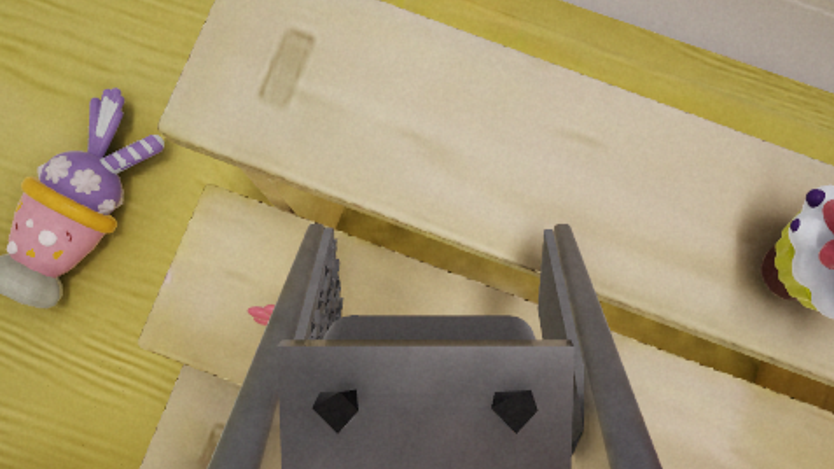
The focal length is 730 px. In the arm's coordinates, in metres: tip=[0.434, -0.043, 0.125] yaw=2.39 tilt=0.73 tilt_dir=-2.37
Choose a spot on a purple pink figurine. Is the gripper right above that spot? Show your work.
Purple pink figurine: pixel (86, 198)
Spot straight below the gripper: (431, 297)
Offset right in the image ≈ -0.159 m
Offset up in the image ≈ 0.051 m
Image right, in the arm's axes = (cos(yaw), sin(yaw)) = (cos(2.39), sin(2.39)) = (-0.731, 0.683)
Image up, in the arm's axes = (-sin(yaw), cos(yaw)) = (-0.683, -0.731)
Move = offset right × image right + offset up × image up = -0.159 × (-0.731, 0.683) + 0.051 × (-0.683, -0.731) = (0.081, -0.146) m
Goal = tip + move = (0.434, -0.043) + (0.081, -0.146) = (0.515, -0.189) m
Distance to move = √(0.081² + (-0.146)²) = 0.167 m
Lined up (within 0.02 m)? 0.167 ≥ 0.02, so no
